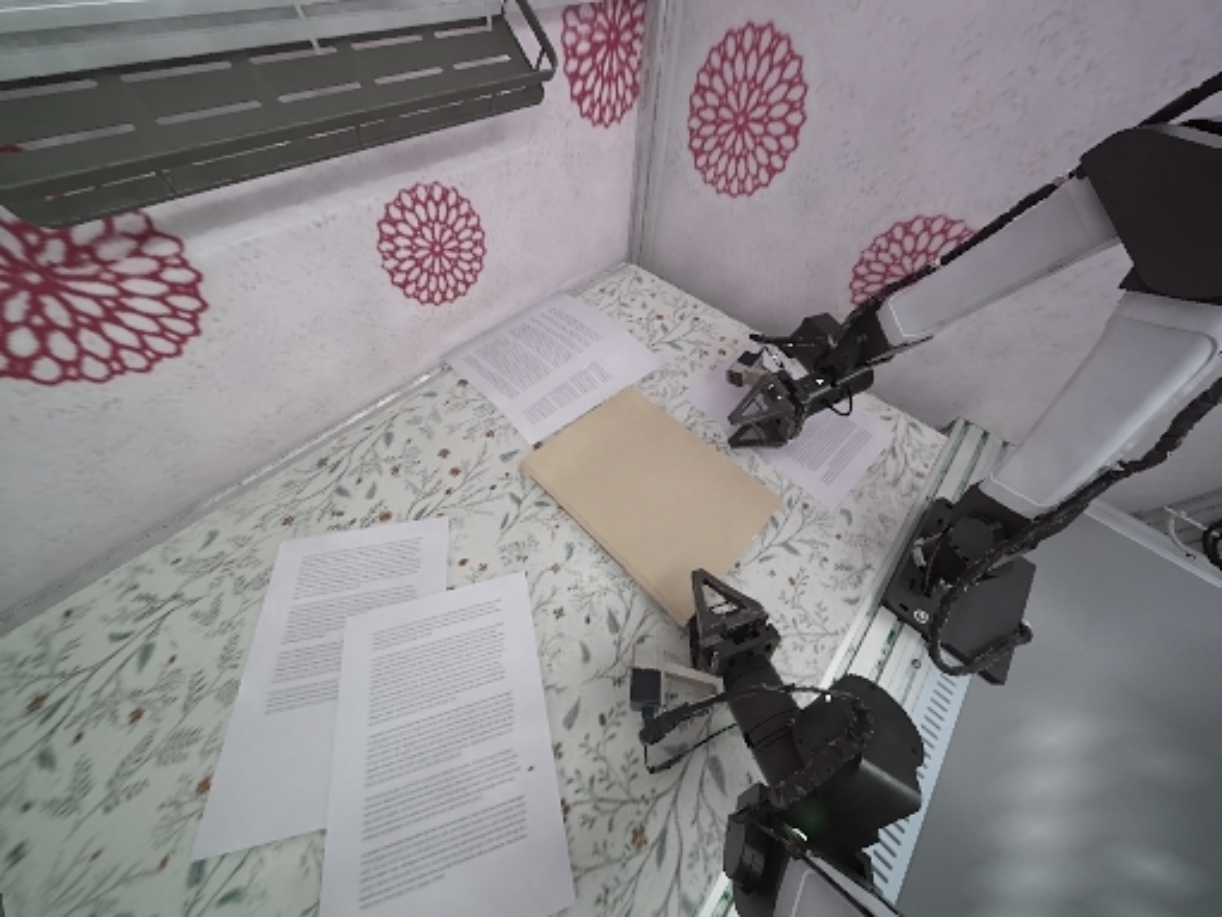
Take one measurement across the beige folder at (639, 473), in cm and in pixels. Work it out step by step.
True span ~ 30.9 cm
Edge pixels: (581, 418), (732, 563)
Span in pixels = sqrt((732 - 581)**2 + (563 - 418)**2) = 209 px
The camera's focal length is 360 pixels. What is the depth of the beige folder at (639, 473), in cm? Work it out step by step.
Distance from the camera = focal length * true span / span in pixels = 360 * 30.9 / 209 = 53.2 cm
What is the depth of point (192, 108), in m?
0.294
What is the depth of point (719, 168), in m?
0.653
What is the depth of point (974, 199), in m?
0.471
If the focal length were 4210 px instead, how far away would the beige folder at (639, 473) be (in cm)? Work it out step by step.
Distance from the camera = focal length * true span / span in pixels = 4210 * 30.9 / 209 = 622.4 cm
